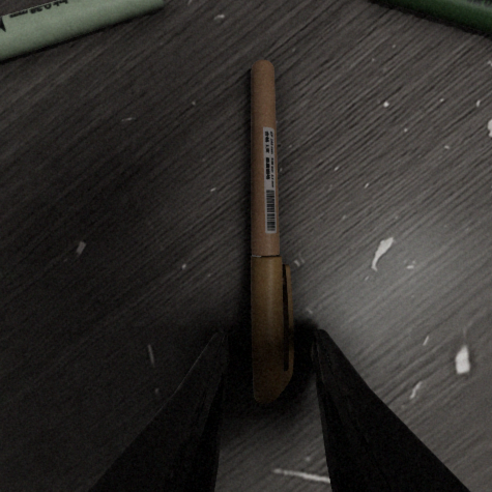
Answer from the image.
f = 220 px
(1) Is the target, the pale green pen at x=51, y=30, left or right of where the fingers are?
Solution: Left, as far as I can tell.
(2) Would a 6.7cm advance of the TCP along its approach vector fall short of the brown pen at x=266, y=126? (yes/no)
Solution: No
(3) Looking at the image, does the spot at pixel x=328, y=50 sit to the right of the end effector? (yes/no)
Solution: Yes
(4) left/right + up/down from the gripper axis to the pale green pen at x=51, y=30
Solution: It's 9.0cm to the left and 12.2cm up in the gripper's frame.
